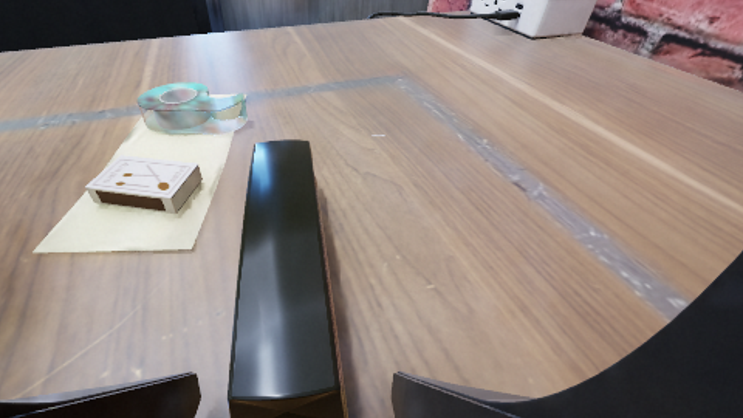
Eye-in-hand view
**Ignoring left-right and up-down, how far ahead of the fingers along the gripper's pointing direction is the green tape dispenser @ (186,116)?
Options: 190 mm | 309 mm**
190 mm

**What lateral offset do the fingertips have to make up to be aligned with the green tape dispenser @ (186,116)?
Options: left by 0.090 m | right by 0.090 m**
left by 0.090 m

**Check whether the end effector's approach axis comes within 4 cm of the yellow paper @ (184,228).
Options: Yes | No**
No

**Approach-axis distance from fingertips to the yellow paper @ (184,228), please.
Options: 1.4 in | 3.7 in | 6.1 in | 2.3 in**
3.7 in

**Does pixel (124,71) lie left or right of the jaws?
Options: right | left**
left

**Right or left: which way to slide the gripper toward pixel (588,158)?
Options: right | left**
right

